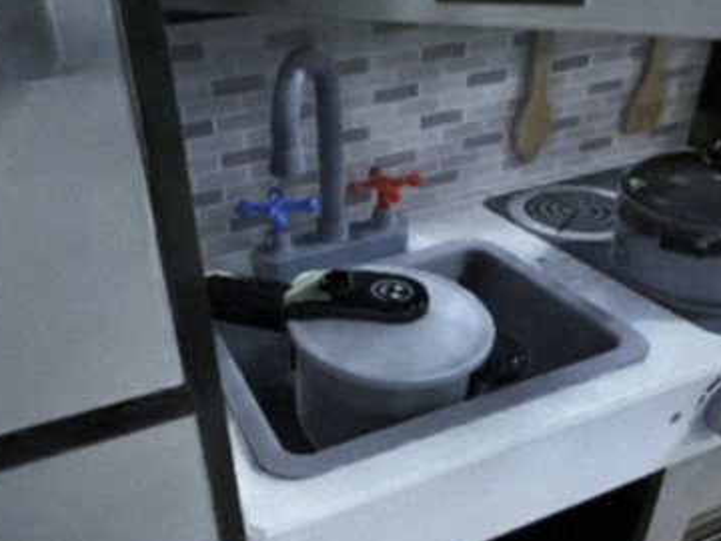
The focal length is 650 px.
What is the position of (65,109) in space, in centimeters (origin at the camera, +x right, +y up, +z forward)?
(-9.0, 4.9, 18.8)

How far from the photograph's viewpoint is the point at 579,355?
44.9 cm

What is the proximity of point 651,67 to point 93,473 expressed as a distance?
24.39 inches

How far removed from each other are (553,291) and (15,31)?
1.279 ft

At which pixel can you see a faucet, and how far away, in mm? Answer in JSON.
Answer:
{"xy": [329, 87], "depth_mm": 442}

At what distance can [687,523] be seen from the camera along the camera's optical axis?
1.735ft

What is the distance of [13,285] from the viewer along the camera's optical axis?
0.20m

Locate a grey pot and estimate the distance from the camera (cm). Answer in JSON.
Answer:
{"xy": [681, 263], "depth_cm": 44.1}

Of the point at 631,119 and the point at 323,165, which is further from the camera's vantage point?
the point at 631,119

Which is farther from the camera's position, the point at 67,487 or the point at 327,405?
the point at 327,405

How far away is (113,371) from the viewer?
233 millimetres

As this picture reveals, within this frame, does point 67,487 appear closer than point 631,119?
Yes

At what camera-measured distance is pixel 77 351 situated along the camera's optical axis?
223 millimetres

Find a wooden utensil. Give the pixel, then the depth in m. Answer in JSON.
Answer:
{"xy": [643, 115], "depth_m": 0.676}

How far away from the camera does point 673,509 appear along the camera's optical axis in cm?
50.9

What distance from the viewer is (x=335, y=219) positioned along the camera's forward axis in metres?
0.49

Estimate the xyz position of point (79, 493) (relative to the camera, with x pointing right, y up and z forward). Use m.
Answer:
(-0.115, -0.091, 0.249)

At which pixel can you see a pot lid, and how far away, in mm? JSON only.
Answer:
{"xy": [687, 175], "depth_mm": 454}

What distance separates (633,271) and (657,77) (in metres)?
0.28

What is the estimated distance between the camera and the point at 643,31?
19.1 centimetres

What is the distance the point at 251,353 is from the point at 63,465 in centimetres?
23.5
